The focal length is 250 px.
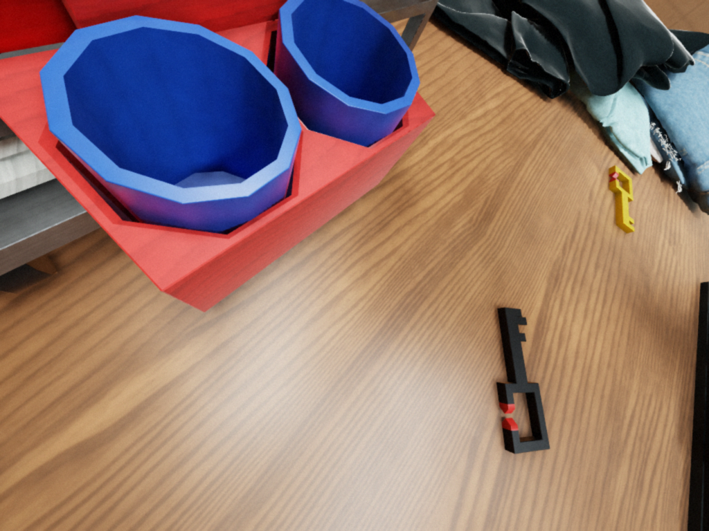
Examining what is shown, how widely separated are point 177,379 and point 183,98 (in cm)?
11.4

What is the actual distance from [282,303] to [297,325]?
0.01 m

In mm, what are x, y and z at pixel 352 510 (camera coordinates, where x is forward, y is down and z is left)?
(124, 122, 1)

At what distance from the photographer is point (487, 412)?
16.6 cm

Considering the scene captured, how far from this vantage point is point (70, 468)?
96mm

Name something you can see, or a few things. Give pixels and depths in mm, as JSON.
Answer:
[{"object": "yellow key", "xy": [624, 218], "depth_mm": 290}, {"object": "black key", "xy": [512, 359], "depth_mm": 176}, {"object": "tumbler", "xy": [115, 111], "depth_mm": 56}]

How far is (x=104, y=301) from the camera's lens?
0.11m

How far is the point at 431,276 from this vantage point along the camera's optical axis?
18.1 cm

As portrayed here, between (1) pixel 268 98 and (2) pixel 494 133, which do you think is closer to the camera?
(1) pixel 268 98

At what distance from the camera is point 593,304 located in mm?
237

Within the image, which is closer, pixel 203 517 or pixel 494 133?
pixel 203 517

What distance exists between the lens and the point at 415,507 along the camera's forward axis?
134 millimetres

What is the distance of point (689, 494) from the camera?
0.686ft

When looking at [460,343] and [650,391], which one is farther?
[650,391]

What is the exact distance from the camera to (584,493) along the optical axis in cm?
17.4

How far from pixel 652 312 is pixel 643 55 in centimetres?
29.7

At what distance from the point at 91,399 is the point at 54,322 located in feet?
0.12

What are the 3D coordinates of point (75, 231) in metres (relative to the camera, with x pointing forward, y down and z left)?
(0.091, -0.012, 0.101)
